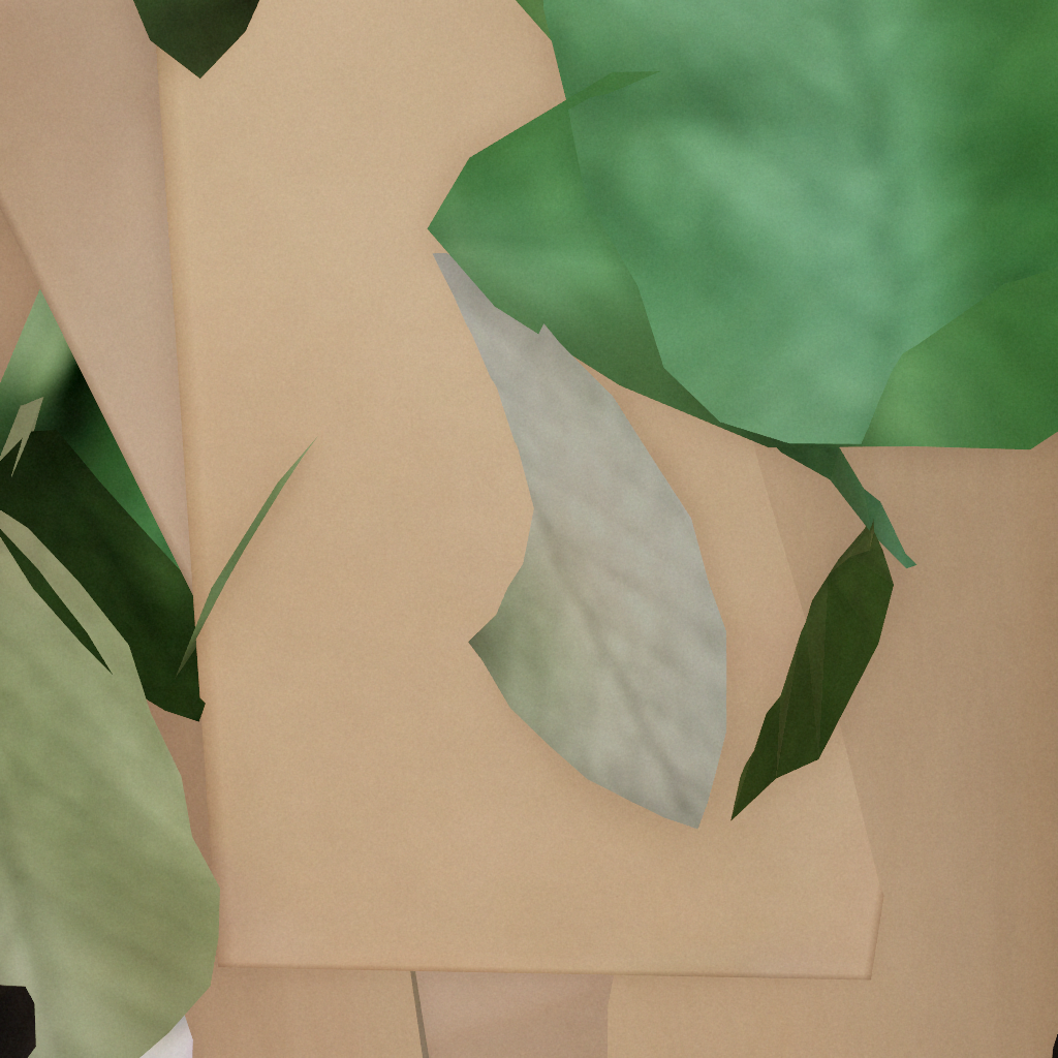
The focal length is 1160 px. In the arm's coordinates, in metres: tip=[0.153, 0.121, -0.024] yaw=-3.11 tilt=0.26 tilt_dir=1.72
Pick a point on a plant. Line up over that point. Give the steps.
Plant: at (750, 194)
Where the gripper would land: (533, 832)
Gap right in the picture ≈ 0.015 m
Gap up in the picture ≈ 0.064 m
Picture right, in the arm's axes = (cos(yaw), sin(yaw)) = (cos(-3.11), sin(-3.11)) = (-1.000, -0.032)
Picture up, in the arm's axes = (-sin(yaw), cos(yaw)) = (0.032, -1.000)
Move = gap right · picture right + gap up · picture up = 0.015 · (-1.000, -0.032) + 0.064 · (0.032, -1.000) = (-0.013, -0.064) m
Goal = tip + move = (0.153, 0.121) + (-0.013, -0.064) = (0.140, 0.057) m
Length of the move = √((-0.013)² + (-0.064)²) = 0.065 m
Lined up already (within 0.02 m)? 0.065 ≥ 0.02, so no
